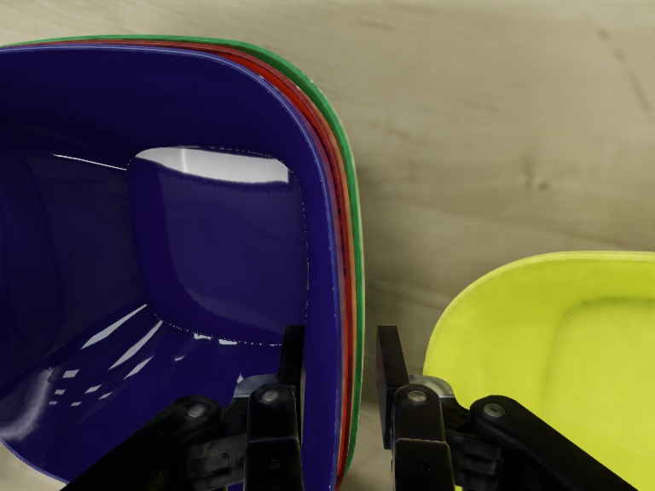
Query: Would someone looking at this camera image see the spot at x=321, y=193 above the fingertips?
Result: yes
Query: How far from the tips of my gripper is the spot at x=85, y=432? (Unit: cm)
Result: 16.8
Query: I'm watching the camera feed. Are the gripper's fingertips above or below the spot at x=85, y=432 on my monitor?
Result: above
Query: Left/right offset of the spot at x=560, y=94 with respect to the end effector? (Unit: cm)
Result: right 9.0
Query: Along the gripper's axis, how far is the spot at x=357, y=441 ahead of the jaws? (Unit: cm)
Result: 9.5
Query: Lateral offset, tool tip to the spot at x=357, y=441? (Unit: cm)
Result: right 1.3
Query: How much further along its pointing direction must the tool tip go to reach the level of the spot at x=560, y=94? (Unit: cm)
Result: 6.6
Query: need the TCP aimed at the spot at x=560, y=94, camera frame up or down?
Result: up
